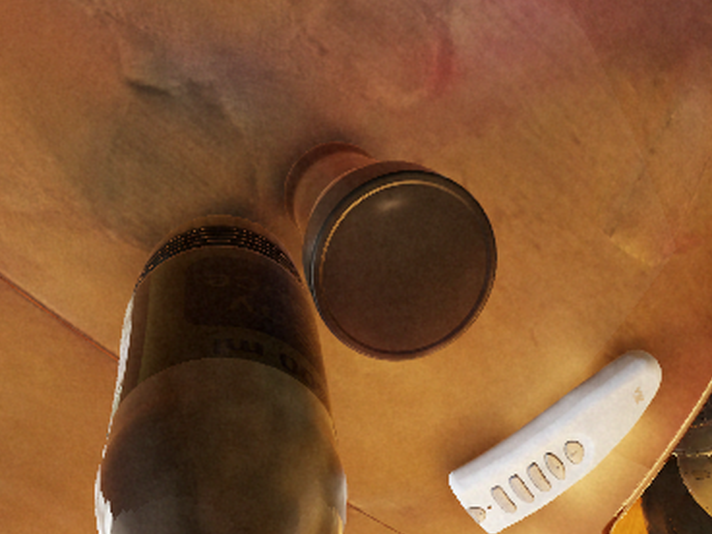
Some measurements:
(1) distance from camera to the dark bottle at (175, 478)?
Solution: about 9.9 cm
(2) distance from camera to the white remote at (567, 445)?
Solution: about 30.2 cm
(3) distance from camera to pixel (132, 484)?
Solution: about 10.1 cm
(4) distance from camera to pixel (167, 403)?
Solution: about 11.4 cm
(5) distance from camera to the wooden chair at (711, 440)?
Solution: about 44.9 cm
(6) distance from camera to pixel (192, 436)?
Solution: about 10.6 cm
(7) Which would the camera see as farther away: pixel (161, 424) or pixel (225, 306)?
Solution: pixel (225, 306)
